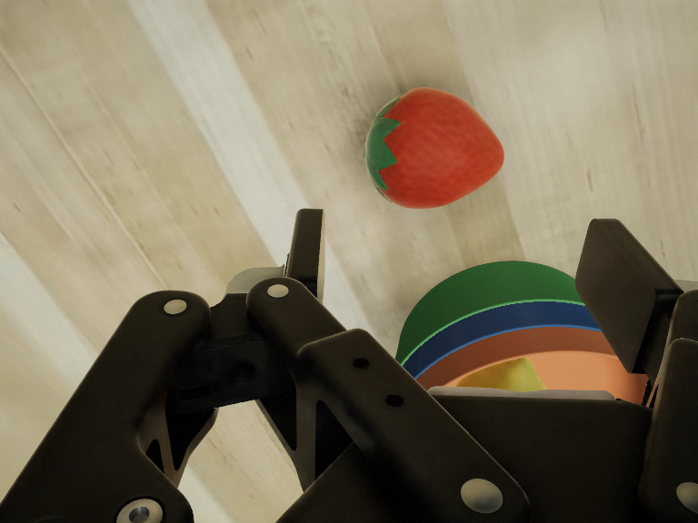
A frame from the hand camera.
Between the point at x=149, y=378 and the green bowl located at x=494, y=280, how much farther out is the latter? 15.8 centimetres
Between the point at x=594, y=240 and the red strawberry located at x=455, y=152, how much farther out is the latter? 4.9 centimetres
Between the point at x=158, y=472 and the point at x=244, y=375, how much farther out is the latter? 3.8 centimetres
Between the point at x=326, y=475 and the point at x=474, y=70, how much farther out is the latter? 14.9 centimetres
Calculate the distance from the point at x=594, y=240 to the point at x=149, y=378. 11.4 centimetres
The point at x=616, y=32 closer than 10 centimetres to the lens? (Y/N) N
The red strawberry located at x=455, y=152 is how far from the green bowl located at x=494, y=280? 6.9 centimetres
